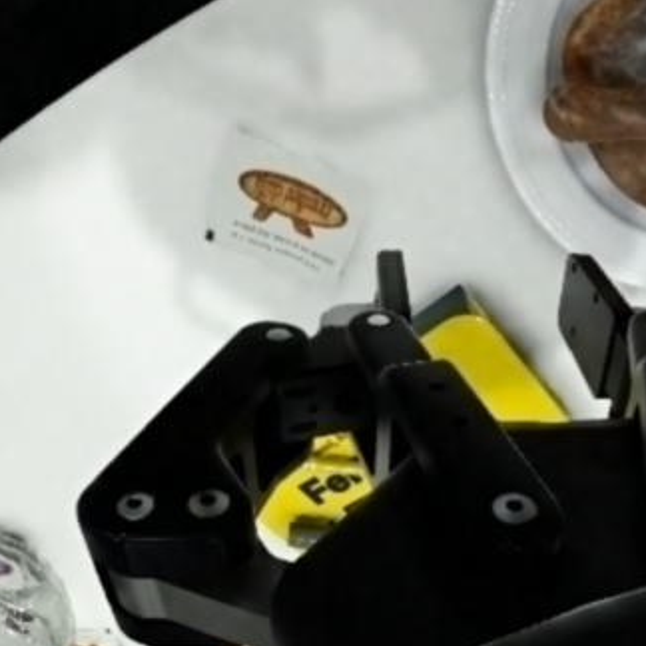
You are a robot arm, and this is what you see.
**So how far away from us is the pepper packet at (322, 228) in this picture?
[A] 0.174 meters
[B] 0.274 meters
[C] 0.433 meters**
[B] 0.274 meters

**Please tell me whether the surface at (345, 116) or the surface at (631, 407) is farther from the camera.
[A] the surface at (345, 116)
[B] the surface at (631, 407)**
[A] the surface at (345, 116)

**Which is farther out, the surface at (278, 461) or the surface at (280, 250)?
[A] the surface at (278, 461)
[B] the surface at (280, 250)**
[B] the surface at (280, 250)

**What's the range from the camera to the surface at (471, 4)?
[A] 0.229 meters
[B] 0.349 meters**
[A] 0.229 meters

**More than 0.05 meters between the camera and the surface at (122, 539)?
[A] Yes
[B] No**
[A] Yes

